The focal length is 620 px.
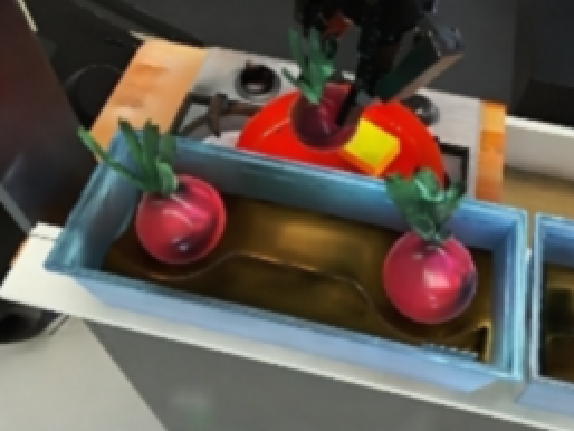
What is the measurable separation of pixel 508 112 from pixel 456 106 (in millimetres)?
794

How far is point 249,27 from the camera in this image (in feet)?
4.754

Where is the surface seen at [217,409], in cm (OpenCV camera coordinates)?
(-7.8, 22.2, 79.1)

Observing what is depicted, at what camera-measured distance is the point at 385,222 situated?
0.406 metres

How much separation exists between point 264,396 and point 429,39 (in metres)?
0.449

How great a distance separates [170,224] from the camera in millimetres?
375

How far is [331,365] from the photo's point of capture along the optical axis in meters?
0.403

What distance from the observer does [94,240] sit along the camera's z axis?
39.5cm

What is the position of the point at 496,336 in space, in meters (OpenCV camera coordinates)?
(0.121, 0.066, 0.360)

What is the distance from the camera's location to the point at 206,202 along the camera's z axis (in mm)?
385

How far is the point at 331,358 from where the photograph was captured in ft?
1.318

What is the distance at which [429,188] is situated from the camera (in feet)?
1.035

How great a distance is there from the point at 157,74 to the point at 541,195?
439 mm

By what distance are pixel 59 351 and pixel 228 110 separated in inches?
26.56
